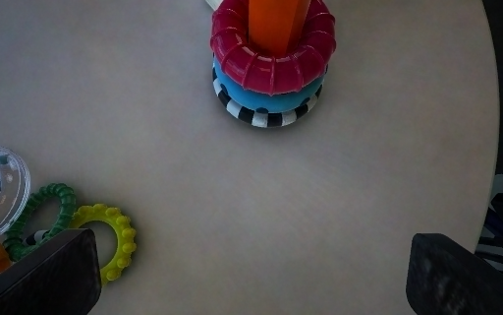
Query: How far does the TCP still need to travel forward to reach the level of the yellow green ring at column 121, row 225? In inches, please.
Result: 4.6
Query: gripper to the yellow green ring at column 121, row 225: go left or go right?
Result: left
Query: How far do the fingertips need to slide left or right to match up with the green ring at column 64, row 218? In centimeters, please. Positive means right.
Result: -14.3
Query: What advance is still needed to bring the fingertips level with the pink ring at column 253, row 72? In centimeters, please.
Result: 10.4
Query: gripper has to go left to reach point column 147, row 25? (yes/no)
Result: Yes.
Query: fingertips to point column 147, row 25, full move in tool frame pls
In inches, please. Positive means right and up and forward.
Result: (-4.3, 5.0, 8.3)
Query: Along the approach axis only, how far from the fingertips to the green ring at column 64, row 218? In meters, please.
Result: 0.102
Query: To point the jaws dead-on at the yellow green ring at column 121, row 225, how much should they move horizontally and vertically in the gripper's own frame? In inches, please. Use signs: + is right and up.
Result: (-4.3, -2.1)
